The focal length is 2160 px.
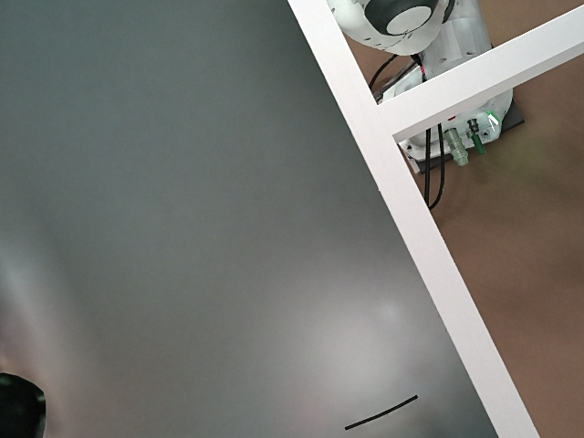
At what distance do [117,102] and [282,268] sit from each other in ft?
1.698

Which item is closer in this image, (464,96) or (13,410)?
(464,96)

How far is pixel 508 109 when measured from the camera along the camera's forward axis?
3.668m

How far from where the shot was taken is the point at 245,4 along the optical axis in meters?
4.596

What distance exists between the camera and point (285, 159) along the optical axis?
4.501 m

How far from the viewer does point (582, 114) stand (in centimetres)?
366.4

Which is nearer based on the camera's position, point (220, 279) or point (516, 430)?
point (516, 430)

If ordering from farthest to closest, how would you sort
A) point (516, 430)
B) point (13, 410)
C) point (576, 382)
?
1. point (13, 410)
2. point (576, 382)
3. point (516, 430)

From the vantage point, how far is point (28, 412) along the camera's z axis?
437.6cm

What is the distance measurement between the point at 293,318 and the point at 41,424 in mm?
556

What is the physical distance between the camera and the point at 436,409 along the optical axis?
432.7 cm

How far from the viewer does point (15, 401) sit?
4378 millimetres

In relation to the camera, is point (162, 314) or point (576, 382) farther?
point (162, 314)

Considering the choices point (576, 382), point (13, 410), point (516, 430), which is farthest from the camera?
point (13, 410)

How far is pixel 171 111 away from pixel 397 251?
0.576 meters

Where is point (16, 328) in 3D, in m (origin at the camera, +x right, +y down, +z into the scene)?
(-0.576, 0.230, 4.515)

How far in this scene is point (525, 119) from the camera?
367.8 centimetres

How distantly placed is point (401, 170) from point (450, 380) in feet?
6.457

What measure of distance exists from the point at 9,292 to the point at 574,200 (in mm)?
1413

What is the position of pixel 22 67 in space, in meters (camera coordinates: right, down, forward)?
(-0.581, -0.325, 4.649)

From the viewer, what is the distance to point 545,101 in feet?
12.073

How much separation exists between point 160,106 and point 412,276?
0.660m

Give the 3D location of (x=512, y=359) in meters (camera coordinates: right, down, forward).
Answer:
(0.366, 0.234, 3.588)
